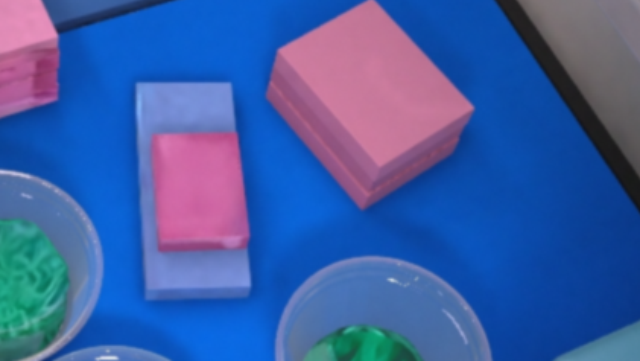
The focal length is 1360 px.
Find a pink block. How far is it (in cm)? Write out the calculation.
Pixel: (193, 185)
Opposite edges: (195, 132), (204, 249)
Size in pixels = sqrt((204 - 195)^2 + (249 - 132)^2) = 117 px
Real size: about 8.4 cm
Depth = focal length * real size / size in pixels = 1360 * 8.4 / 117 = 97.6 cm
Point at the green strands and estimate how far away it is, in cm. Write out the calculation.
Pixel: (41, 273)
Opposite edges: (17, 237), (66, 301)
Size in pixels = sqrt((66 - 17)^2 + (301 - 237)^2) = 81 px
Real size: about 5.3 cm
Depth = focal length * real size / size in pixels = 1360 * 5.3 / 81 = 89.0 cm
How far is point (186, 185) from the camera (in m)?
0.92
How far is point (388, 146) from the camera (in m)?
0.93
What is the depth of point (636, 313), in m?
0.95
